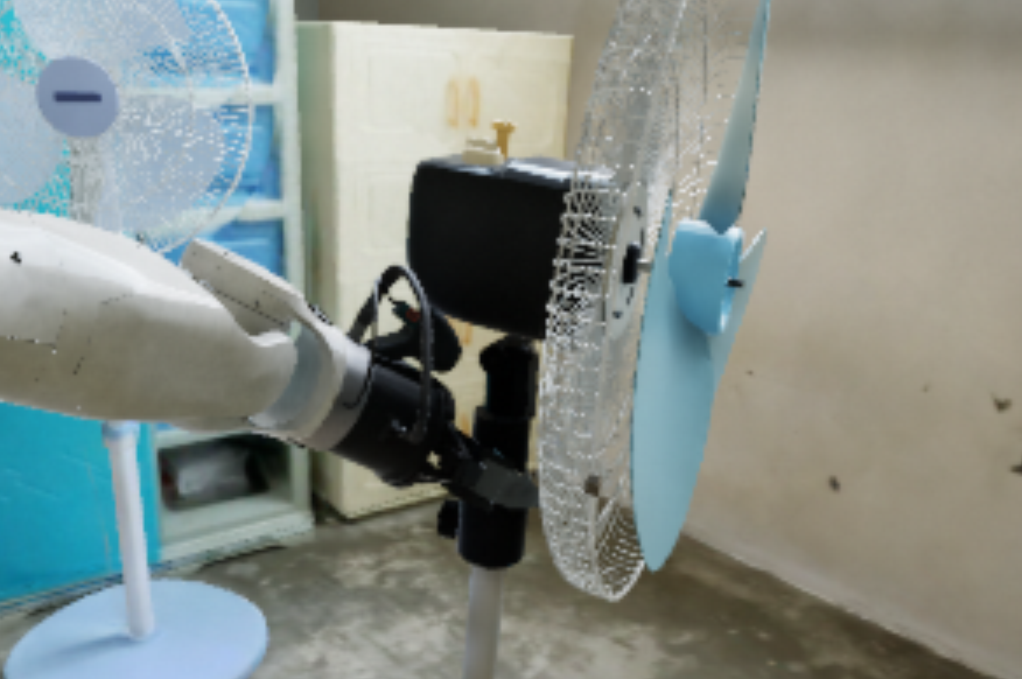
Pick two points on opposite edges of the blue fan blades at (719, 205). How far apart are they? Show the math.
Actual size: about 28.9 cm
Edges: (637, 536), (769, 5)
Size in the image = sqrt((769 - 637)^2 + (536 - 5)^2) = 547 px
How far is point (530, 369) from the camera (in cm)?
65.9
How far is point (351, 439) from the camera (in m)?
0.597
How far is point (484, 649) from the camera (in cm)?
73.5
